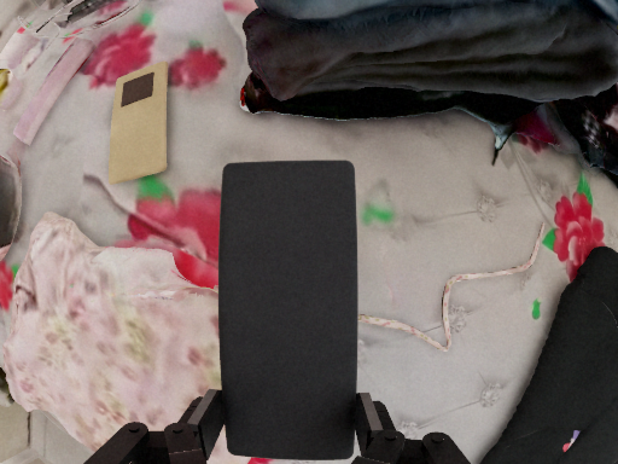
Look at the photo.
Tell me how far into the scene the dark grey garment seen at <479, 57> sits, measured from the camera. Answer in centimetres. No need to be exact. Use a full sentence.
=> In camera coordinates, the dark grey garment seen at <479, 57> has a depth of 16 centimetres.
State the lateral offset of the dark grey garment seen at <479, 57> with respect to the gripper tips. Answer in centimetres. No need to be exact. Use a full sentence.
=> The off-center distance of the dark grey garment seen at <479, 57> from the gripper centerline is 13 centimetres right.
Is the target, the beige rectangular slab, left or right of where the fingers are? Use a full sentence.
=> Relative to the gripper, the beige rectangular slab is on the left.
At what distance from the camera does the beige rectangular slab appear (centimetres)? No need to be exact. Use a full sentence.
=> The image puts the beige rectangular slab at a depth of 29 centimetres.
